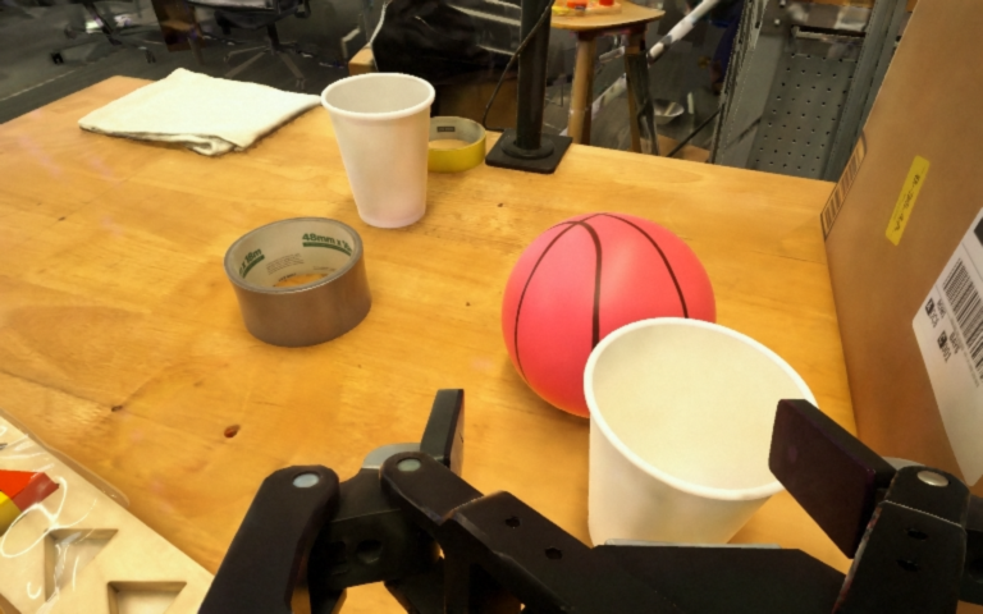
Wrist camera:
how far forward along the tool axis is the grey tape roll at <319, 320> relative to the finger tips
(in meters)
0.205
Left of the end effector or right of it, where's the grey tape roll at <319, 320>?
left
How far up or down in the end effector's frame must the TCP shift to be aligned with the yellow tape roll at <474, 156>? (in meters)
up by 0.058
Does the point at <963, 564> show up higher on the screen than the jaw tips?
no
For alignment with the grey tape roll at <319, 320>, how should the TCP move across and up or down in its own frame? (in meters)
left by 0.153, then down by 0.040
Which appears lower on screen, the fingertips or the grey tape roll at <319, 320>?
the fingertips
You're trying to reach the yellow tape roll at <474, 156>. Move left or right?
left
